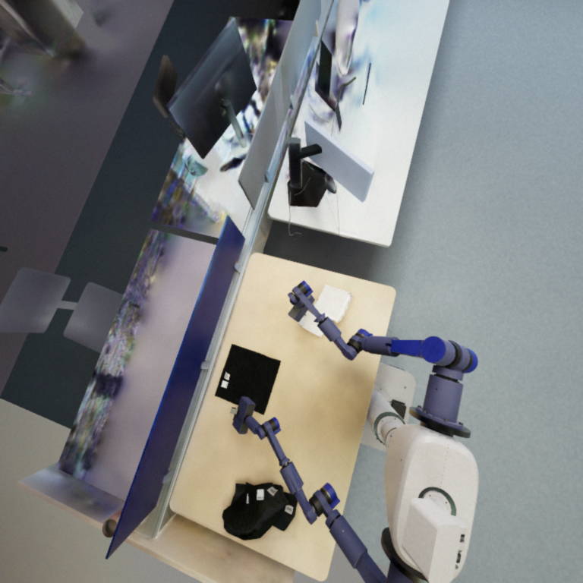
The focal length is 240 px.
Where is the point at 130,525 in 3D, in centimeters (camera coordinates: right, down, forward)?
(-70.0, 102.1, 106.0)

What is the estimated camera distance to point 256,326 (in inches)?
56.90

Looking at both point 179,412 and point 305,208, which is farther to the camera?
point 305,208

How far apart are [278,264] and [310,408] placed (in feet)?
2.756

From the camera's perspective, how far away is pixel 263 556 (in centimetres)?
134.5

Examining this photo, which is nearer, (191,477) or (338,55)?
(191,477)

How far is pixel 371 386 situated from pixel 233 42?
1977 millimetres

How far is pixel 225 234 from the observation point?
3.906 ft

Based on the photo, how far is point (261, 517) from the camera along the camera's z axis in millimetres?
1176

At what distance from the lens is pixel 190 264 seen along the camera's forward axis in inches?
64.43

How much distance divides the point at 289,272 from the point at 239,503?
124.5cm

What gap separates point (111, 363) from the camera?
1581 mm

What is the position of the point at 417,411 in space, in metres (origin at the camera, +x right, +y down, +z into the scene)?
(0.398, 0.379, 0.766)

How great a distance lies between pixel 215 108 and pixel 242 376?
155.7 centimetres

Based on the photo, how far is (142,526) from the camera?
1.265 m

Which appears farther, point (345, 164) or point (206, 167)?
point (206, 167)

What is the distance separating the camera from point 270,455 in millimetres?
1309
